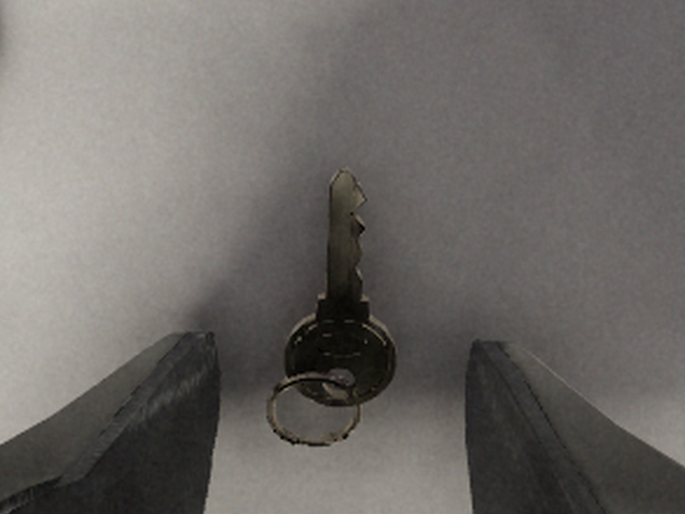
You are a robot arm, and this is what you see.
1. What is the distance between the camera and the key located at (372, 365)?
5.9 in
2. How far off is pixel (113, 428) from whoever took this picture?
4.2 in
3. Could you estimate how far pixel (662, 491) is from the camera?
3.6 in
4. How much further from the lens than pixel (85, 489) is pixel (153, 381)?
1.1 in
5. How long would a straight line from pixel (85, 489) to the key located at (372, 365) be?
2.5 in
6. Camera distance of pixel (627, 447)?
4.0 in
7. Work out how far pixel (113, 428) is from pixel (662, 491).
2.1 in
